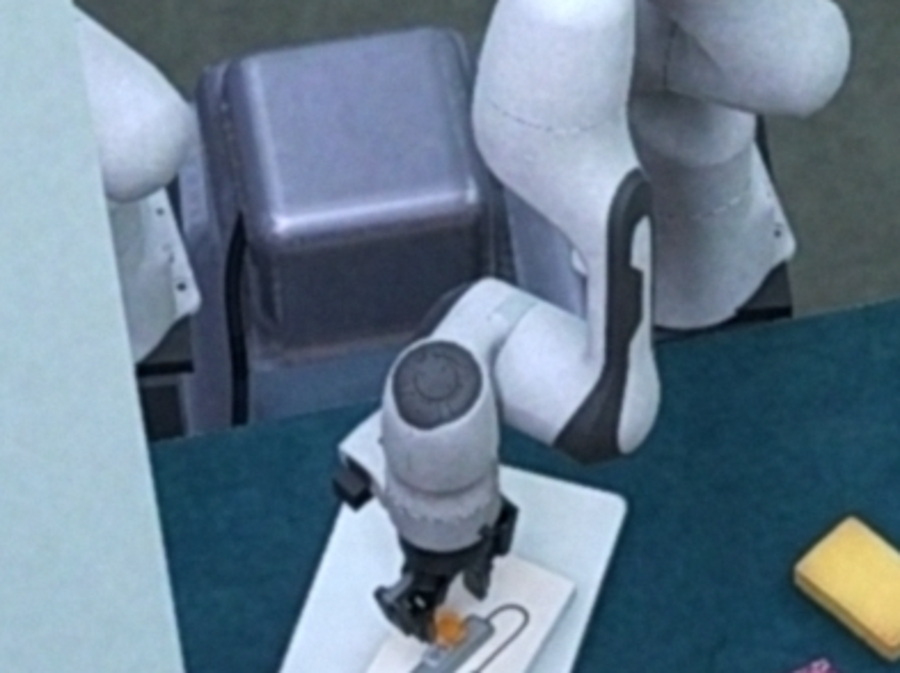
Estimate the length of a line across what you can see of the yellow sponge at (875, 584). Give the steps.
True size ≈ 7.2 cm
Endpoints: (843, 624), (899, 556)
Size in the image = √((899 − 843)² + (624 − 556)²) = 88 px
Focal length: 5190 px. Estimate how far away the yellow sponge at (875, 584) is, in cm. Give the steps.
Depth = focal length × true size ÷ size in the image = 5190 × 7.2 ÷ 88 = 424.6 cm
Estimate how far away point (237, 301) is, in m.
4.420
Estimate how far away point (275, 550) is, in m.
4.216
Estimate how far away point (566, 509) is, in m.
4.227
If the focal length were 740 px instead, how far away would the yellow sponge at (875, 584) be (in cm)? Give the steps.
Depth = focal length × true size ÷ size in the image = 740 × 7.2 ÷ 88 = 60.5 cm
